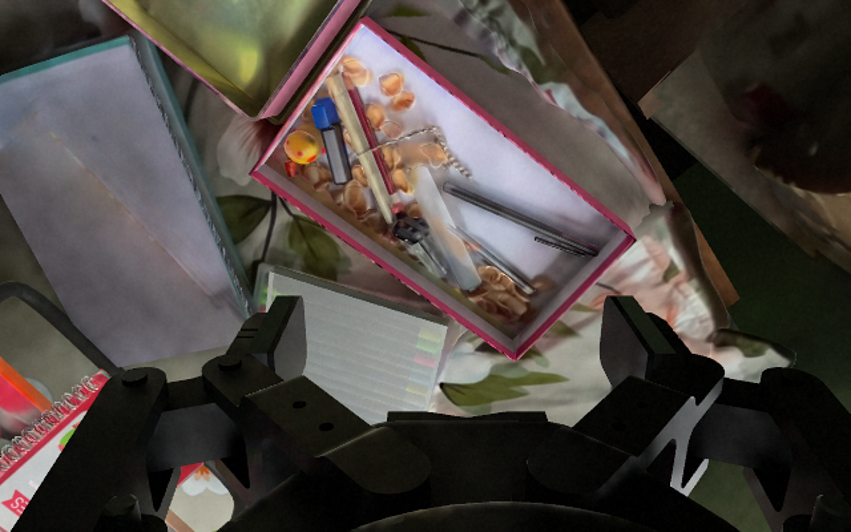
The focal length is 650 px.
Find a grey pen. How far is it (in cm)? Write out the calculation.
Location: (493, 205)
Edges: (441, 188), (596, 256)
Apparent size = sqrt((596 - 441)**2 + (256 - 188)**2) = 169 px
True size ~ 15.0 cm
Distance from the camera = focal length * true size / apparent size = 650 * 15.0 / 169 = 57.7 cm
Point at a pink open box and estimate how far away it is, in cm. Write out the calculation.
Location: (354, 104)
Edges: (305, 93), (583, 293)
Apparent size = sqrt((583 - 305)**2 + (293 - 93)**2) = 342 px
True size ~ 29.4 cm
Distance from the camera = focal length * true size / apparent size = 650 * 29.4 / 342 = 55.9 cm
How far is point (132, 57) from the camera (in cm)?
52.1
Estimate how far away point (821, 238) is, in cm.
76.4
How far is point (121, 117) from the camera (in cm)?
54.2
